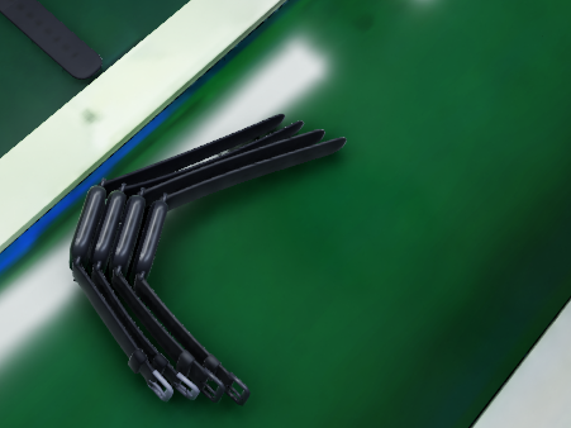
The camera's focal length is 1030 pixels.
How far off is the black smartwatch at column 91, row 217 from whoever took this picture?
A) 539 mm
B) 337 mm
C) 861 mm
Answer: A) 539 mm
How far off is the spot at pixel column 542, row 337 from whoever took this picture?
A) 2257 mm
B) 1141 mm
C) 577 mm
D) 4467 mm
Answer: C) 577 mm
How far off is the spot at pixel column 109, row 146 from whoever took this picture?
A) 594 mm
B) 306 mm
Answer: A) 594 mm
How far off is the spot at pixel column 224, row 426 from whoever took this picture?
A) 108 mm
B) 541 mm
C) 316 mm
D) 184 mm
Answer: B) 541 mm
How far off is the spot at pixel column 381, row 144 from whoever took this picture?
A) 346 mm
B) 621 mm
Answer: B) 621 mm
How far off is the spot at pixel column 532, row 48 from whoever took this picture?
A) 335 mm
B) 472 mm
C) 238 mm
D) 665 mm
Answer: D) 665 mm
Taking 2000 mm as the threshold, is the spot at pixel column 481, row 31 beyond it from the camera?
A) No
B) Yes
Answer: A) No
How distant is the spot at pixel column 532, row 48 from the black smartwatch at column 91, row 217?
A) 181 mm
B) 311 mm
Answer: B) 311 mm
